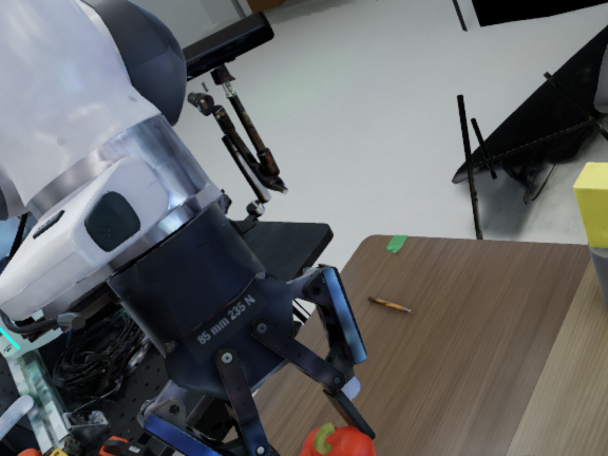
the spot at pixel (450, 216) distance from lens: 84 inches
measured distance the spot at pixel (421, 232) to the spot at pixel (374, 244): 47 inches
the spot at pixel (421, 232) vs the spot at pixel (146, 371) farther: the spot at pixel (421, 232)
